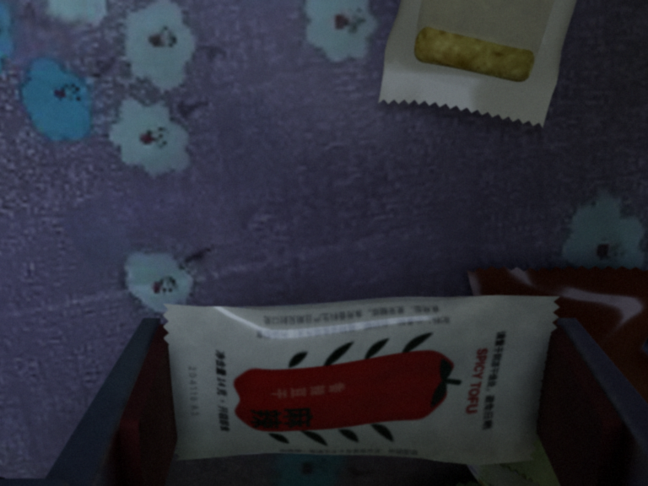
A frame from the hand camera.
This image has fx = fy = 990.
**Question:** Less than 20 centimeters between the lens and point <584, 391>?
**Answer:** yes

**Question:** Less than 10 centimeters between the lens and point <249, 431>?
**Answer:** no

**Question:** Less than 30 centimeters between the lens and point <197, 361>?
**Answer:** yes

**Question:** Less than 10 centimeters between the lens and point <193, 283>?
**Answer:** no

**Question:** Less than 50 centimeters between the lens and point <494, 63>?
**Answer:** yes

